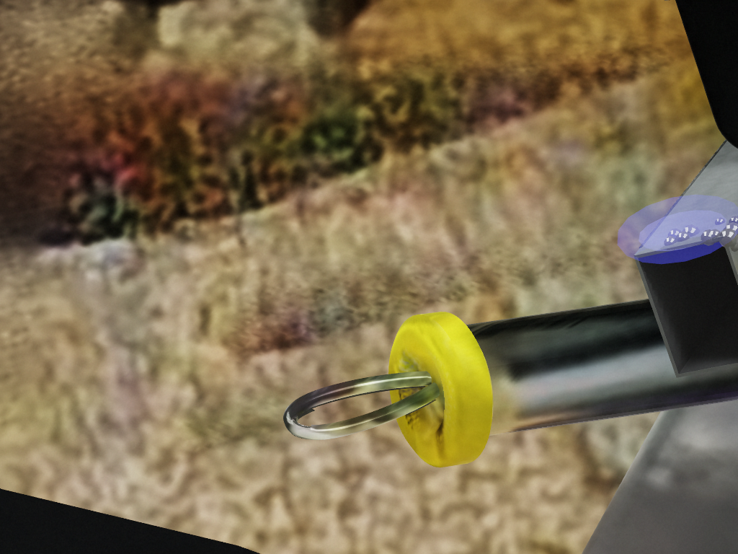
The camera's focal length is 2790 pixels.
| nearer the camera, point (499, 394) or point (698, 180) | Point (698, 180). |
| Euclidean distance point (628, 379) to the utensil at pixel (551, 368) | 1.9 centimetres. |
| the utensil at pixel (551, 368) depth | 57.2 centimetres. |
| which farther point (654, 391) or point (676, 275) | Point (654, 391). |
| camera distance point (628, 379) minus point (669, 311) | 16.4 centimetres. |
| point (596, 399) depth estimate | 57.9 centimetres. |
